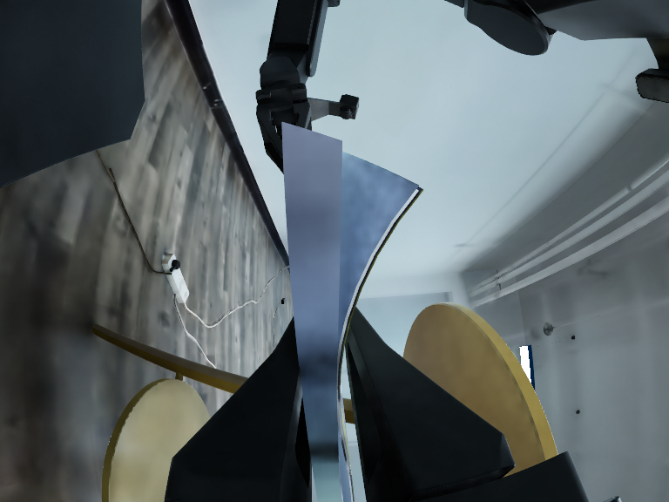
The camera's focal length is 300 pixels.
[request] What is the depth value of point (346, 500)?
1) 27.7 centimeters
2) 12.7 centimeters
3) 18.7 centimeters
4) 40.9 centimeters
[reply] 2
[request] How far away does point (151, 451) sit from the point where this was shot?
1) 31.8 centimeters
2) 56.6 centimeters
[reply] 1
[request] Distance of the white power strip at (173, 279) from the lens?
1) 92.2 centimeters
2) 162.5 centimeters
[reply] 1
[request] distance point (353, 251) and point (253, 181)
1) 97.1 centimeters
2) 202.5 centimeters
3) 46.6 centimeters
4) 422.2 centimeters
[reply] 2
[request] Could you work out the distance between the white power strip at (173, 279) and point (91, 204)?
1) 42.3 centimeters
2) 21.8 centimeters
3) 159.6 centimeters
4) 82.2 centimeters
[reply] 1
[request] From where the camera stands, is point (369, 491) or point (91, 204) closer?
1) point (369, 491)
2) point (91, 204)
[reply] 1
